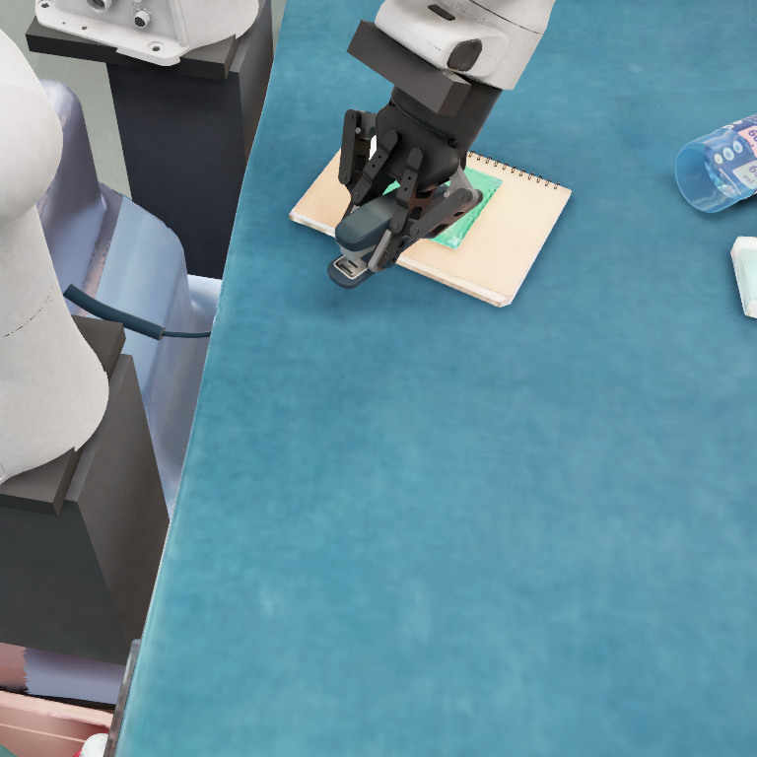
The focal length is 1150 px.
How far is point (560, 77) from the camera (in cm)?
116.7
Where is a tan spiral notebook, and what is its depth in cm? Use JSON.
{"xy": [525, 223], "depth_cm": 103.8}
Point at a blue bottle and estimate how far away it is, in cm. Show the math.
Location: (717, 187)
Edge pixels: (709, 133), (740, 200)
Span in pixels = √((740 - 709)² + (200 - 133)²) = 74 px
True span ≈ 6.6 cm
Depth = focal length · true span / span in pixels = 1150 · 6.6 / 74 = 102.6 cm
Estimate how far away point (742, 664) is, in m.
0.811
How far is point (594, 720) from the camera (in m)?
0.783
